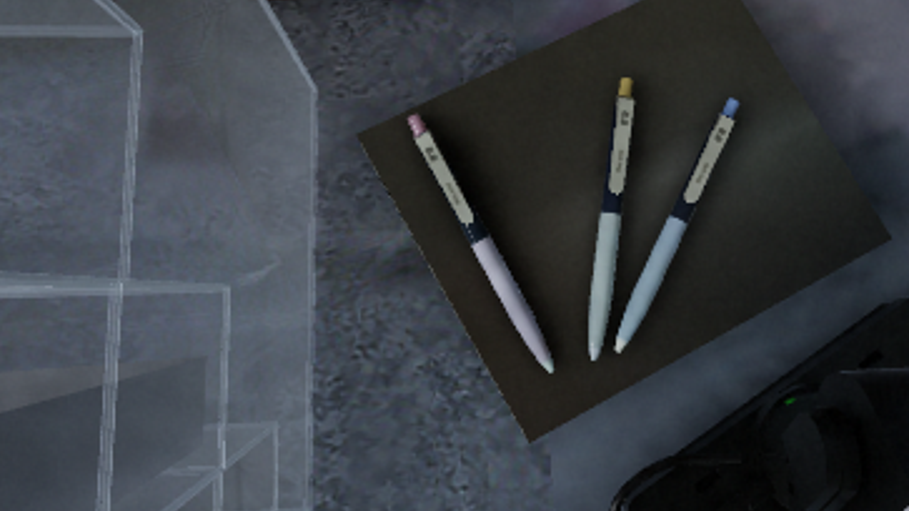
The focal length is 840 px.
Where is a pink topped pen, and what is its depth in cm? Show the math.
Pixel: (517, 311)
Edges: (412, 115), (551, 370)
Apparent size = sqrt((551 - 412)**2 + (370 - 115)**2) = 290 px
Real size ~ 14.4 cm
Depth = focal length * real size / apparent size = 840 * 14.4 / 290 = 41.7 cm
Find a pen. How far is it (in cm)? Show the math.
Pixel: (684, 206)
Edges: (617, 350), (734, 100)
Apparent size = sqrt((734 - 617)**2 + (350 - 100)**2) = 276 px
Real size ~ 14.4 cm
Depth = focal length * real size / apparent size = 840 * 14.4 / 276 = 43.8 cm
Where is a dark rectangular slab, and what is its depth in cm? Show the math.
Pixel: (522, 134)
Edges: (443, 289), (798, 89)
Apparent size = sqrt((798 - 443)**2 + (289 - 89)**2) = 407 px
Real size ~ 22.0 cm
Depth = focal length * real size / apparent size = 840 * 22.0 / 407 = 45.4 cm
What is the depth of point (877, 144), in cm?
50.5
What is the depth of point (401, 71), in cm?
48.2
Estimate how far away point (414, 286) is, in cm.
46.0
